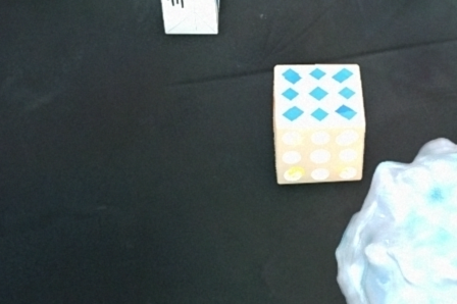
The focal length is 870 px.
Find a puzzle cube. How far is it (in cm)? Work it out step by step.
Pixel: (314, 118)
Endpoints: (319, 65), (319, 181)
Size in the image = 181 − 65 = 116 px
Actual size ≈ 7.6 cm
Depth = focal length × actual size / size in the image = 870 × 7.6 / 116 = 57.0 cm
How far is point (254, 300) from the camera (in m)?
0.515
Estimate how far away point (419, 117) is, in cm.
62.6
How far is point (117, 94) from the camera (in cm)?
63.4
